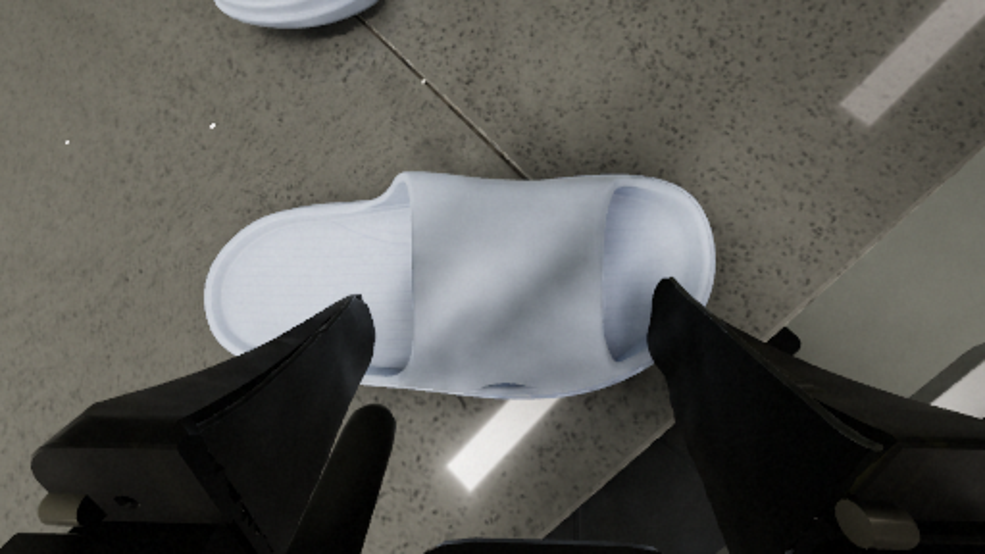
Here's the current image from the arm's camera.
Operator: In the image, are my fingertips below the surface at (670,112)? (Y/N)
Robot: Y.
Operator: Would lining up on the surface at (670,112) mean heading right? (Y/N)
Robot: Y
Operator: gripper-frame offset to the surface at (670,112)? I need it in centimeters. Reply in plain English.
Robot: The hand-frame displacement from the fingertips to the surface at (670,112) is 7.6 cm to the right, 5.3 cm up and 9.3 cm forward.
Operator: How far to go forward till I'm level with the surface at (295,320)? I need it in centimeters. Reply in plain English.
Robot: Around 4.1 cm to go.
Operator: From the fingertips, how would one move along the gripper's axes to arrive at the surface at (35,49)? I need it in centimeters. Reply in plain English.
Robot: The fingertips need to go 32.1 cm to the left, 8.4 cm up and 17.8 cm forward.
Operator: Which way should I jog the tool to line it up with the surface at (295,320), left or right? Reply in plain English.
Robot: It's left for the surface at (295,320).
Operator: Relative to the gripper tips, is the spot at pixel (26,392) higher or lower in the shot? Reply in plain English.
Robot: The spot at pixel (26,392) is lower in the shot.
